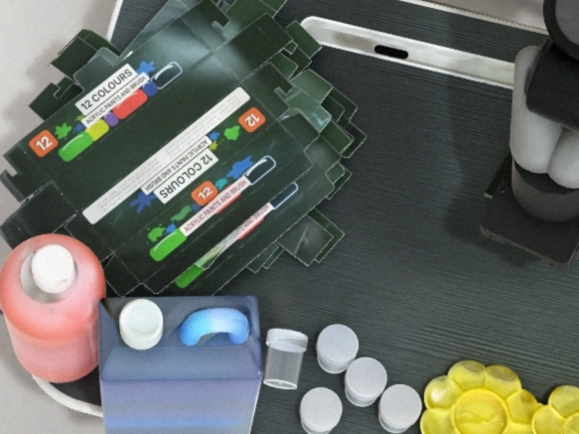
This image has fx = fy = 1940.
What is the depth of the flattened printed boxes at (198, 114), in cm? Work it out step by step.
Physical size: about 22.8 cm
Endpoints: (64, 226), (291, 38)
Size in pixels = sqrt((291 - 64)^2 + (226 - 38)^2) = 295 px
Distance from the camera = focal length * physical size / size in pixels = 1940 * 22.8 / 295 = 149.9 cm
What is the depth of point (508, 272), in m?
1.432
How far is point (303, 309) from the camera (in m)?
1.419
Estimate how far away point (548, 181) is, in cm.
126.5
